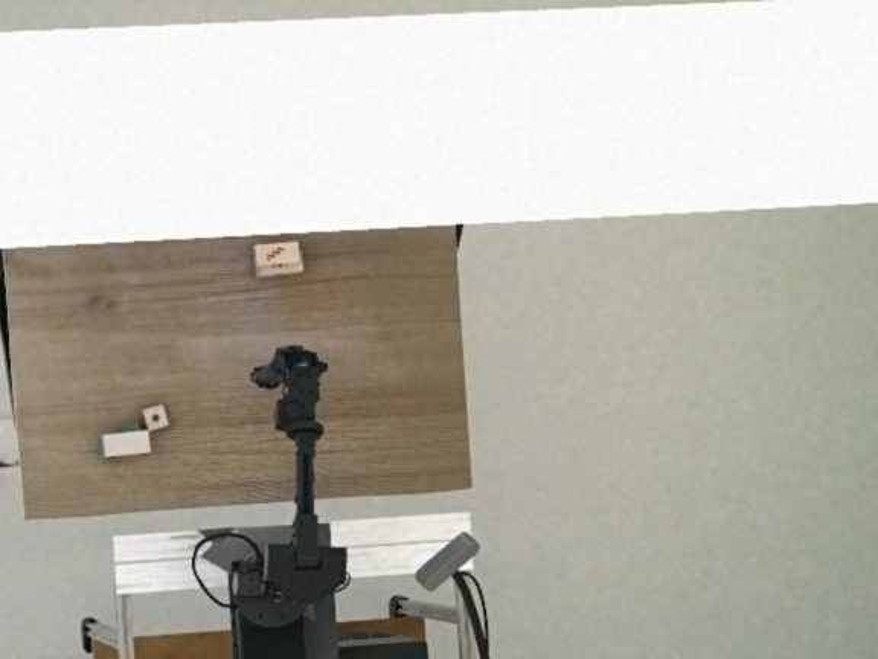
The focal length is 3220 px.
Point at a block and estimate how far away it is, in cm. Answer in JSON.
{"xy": [278, 250], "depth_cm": 441.4}
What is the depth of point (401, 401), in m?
4.480
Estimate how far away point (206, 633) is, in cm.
478.8
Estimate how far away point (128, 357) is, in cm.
441.9
